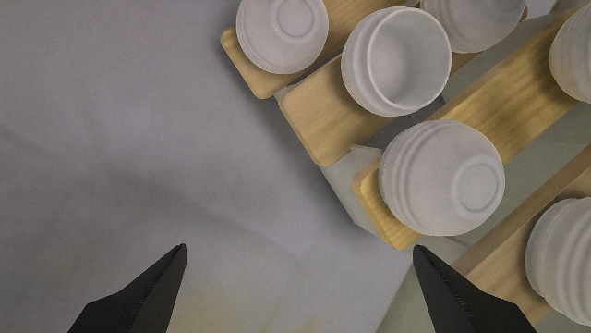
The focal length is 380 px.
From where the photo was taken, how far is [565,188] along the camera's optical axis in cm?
19.3

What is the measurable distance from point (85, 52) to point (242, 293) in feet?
0.766

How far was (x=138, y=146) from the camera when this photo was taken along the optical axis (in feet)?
0.976

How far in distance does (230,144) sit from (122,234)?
11.2 centimetres

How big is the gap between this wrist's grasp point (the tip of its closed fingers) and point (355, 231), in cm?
25.7

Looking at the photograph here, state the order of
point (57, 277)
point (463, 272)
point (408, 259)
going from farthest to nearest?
point (408, 259)
point (57, 277)
point (463, 272)

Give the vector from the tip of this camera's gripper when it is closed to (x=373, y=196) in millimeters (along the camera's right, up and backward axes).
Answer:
(42, 9, -85)

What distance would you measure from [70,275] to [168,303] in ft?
0.785

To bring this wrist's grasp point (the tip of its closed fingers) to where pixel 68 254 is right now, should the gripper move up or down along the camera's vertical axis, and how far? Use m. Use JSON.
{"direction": "down", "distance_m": 0.042}

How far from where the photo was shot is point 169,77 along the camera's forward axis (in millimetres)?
298

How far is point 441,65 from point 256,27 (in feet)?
0.364

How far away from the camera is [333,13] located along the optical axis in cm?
28.1

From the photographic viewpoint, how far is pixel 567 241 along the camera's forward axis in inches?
6.55

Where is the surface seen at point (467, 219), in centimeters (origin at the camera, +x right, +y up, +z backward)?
(8.0, -2.5, -17.5)

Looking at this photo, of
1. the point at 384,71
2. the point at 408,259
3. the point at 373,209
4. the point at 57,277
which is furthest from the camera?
the point at 408,259

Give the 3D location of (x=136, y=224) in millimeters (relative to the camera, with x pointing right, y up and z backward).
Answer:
(-128, -46, -305)

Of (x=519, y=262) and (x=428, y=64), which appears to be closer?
(x=519, y=262)

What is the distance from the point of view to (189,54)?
0.301 m

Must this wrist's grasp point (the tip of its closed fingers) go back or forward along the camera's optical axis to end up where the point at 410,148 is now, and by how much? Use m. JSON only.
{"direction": "forward", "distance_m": 0.058}

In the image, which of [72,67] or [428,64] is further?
[72,67]

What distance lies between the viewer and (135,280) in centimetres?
9.7

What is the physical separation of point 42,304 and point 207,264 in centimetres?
12.5

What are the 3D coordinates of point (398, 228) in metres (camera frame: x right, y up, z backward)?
(0.059, -0.035, -0.219)

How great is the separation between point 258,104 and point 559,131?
0.239 metres

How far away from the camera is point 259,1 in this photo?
0.225 meters

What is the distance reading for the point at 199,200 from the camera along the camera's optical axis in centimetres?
31.9

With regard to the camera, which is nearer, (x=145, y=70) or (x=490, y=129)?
(x=490, y=129)
